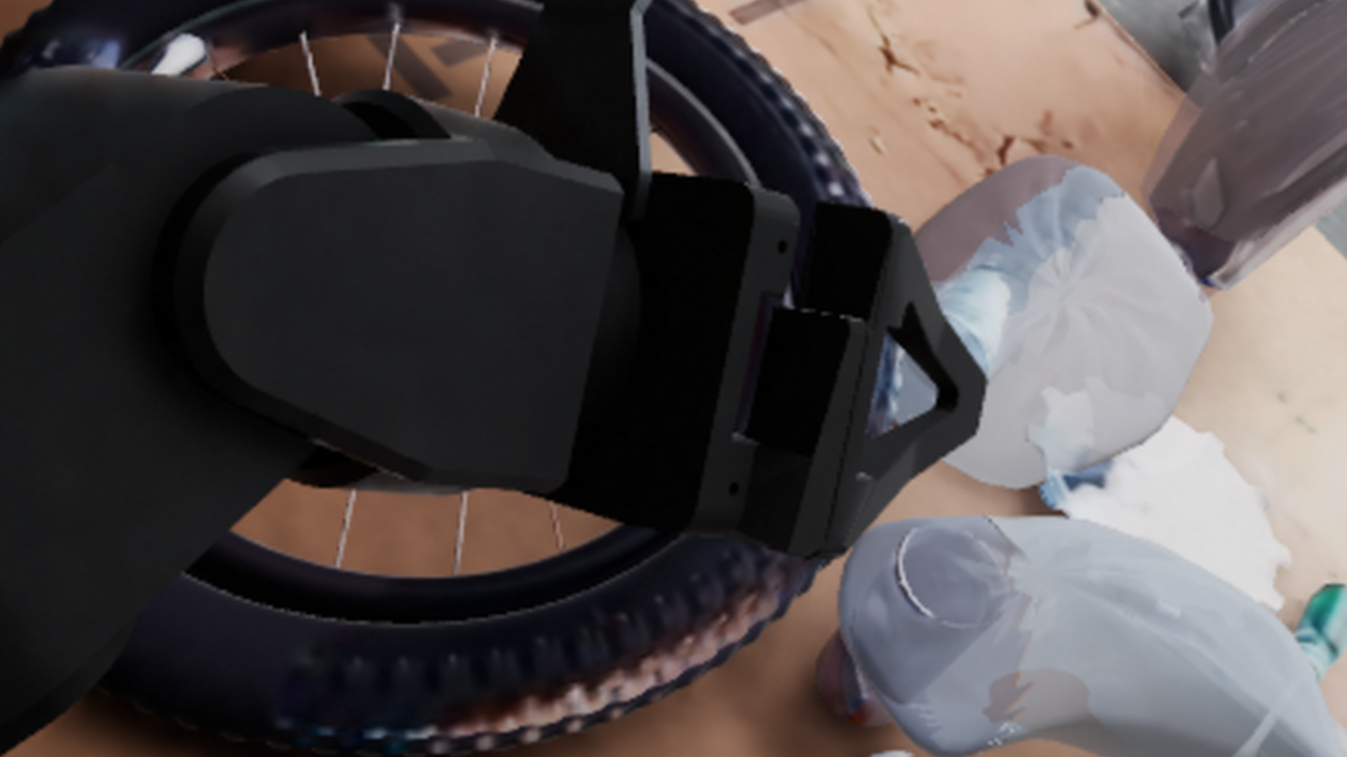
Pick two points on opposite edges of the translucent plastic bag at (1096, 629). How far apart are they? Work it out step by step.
True span ≈ 10.5 cm
Edges: (1083, 750), (1108, 525)
Span in pixels = √((1108 − 1083)² + (750 − 525)²) = 226 px
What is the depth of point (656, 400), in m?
0.33
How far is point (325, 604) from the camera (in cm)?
70.0
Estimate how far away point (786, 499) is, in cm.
33.1
